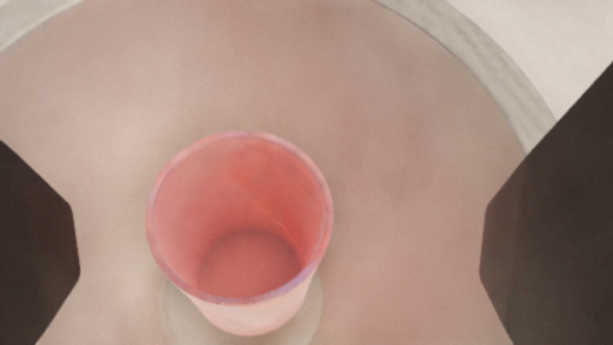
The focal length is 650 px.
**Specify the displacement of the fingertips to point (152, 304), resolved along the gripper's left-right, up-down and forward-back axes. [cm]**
left by 4.1 cm, down by 6.1 cm, forward by 8.0 cm

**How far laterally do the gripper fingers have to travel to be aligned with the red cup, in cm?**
left by 2.0 cm

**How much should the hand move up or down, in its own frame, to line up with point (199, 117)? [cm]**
down by 1.2 cm

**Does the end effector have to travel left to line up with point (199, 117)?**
yep

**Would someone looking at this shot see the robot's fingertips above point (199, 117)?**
nope

